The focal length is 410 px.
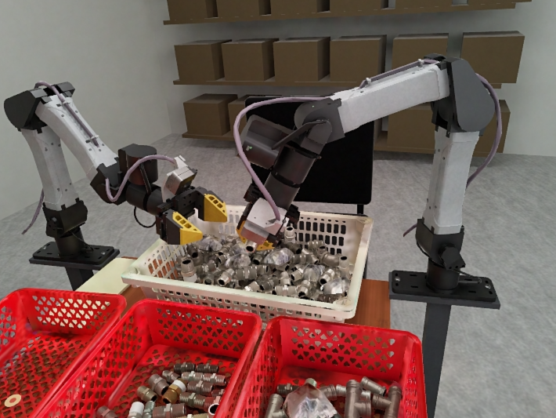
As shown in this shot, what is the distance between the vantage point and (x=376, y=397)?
63.1cm

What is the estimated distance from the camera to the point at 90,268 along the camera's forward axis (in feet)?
3.352

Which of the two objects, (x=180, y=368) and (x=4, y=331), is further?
(x=4, y=331)

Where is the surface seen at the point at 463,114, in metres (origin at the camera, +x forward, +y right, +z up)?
(0.655, 0.295, 0.149)

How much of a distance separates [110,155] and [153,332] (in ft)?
1.200

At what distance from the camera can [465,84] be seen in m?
0.633

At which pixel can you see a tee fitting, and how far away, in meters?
(388,404), 0.622 meters

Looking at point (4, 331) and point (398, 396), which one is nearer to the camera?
point (398, 396)

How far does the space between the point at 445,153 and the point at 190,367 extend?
1.870ft

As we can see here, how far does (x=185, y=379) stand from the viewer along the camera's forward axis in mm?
692

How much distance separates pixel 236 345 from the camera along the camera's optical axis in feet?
2.412

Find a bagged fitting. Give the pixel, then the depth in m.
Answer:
(273, 258), 0.896 m

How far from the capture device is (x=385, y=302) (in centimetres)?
85.6

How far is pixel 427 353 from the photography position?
926 mm

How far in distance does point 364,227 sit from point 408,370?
1.056 ft

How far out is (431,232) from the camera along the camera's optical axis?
77.4cm

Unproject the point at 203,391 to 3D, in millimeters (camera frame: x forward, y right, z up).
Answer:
(667, -120, -292)

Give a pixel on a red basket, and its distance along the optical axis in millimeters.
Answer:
(23, 307), 818 millimeters

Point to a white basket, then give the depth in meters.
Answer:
[359, 251], 0.808 meters

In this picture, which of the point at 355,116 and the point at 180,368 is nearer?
the point at 355,116

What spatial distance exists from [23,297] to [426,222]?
798 millimetres
